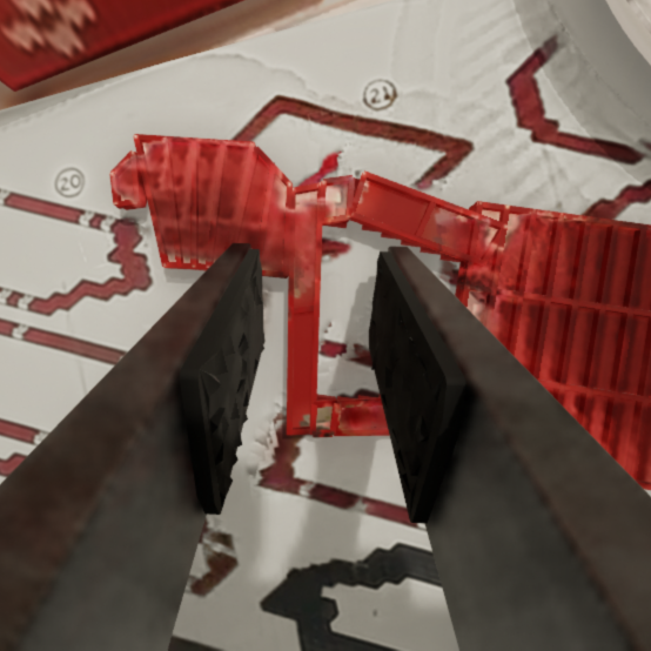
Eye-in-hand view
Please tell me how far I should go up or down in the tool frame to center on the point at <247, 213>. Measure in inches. up: 0.7
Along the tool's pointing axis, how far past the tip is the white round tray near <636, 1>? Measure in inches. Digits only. 0.7
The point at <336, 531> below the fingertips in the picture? yes
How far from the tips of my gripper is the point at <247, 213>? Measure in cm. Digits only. 2.6
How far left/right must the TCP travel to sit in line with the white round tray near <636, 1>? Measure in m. right: 0.060
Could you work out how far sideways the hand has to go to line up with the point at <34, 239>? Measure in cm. left: 7.1
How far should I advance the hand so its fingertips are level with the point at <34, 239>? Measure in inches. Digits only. 0.5
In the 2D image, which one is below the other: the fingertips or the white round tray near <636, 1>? the fingertips
